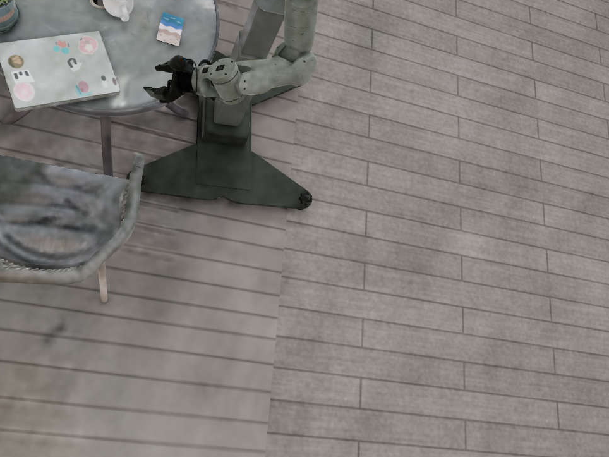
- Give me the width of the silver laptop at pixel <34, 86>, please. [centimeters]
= 31
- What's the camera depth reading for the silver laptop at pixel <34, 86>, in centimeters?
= 160
